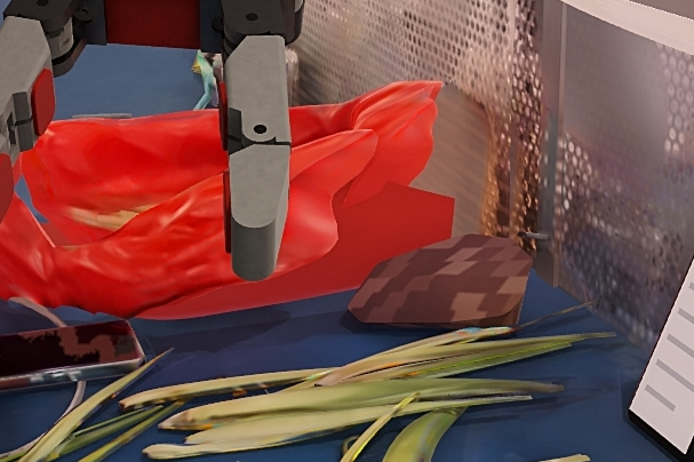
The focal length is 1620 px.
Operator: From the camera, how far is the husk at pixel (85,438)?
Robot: 105.0 cm.
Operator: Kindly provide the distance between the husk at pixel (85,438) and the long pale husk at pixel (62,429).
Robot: 1.6 cm.
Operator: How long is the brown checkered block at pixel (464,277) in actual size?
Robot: 12.2 cm.
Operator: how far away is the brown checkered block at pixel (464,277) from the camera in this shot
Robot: 119.9 cm.
